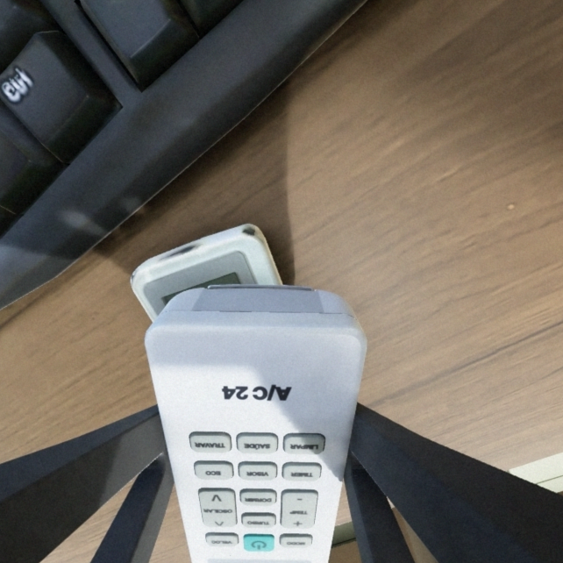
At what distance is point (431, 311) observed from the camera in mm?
110

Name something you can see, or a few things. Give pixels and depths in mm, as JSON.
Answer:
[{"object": "white remote control", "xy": [243, 355], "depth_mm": 52}]

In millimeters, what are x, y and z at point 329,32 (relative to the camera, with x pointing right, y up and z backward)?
(12, 64, -61)

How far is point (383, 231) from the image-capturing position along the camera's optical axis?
0.094 m

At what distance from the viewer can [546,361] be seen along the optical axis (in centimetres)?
12.4

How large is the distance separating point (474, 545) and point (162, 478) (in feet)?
0.205

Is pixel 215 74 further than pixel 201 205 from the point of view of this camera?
No

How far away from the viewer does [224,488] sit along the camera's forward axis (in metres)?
0.072

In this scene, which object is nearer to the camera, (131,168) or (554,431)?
(131,168)

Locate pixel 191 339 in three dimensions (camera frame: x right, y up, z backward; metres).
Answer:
(-0.017, -0.011, -0.050)

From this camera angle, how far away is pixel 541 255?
9.9 cm

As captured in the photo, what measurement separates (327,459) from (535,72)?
0.398 ft

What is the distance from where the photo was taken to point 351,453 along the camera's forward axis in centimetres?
6.6

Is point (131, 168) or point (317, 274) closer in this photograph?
point (131, 168)

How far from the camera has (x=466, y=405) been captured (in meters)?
0.137

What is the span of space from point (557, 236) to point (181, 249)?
0.133m

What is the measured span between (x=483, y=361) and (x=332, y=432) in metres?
0.101

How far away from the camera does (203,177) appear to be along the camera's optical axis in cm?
8.4
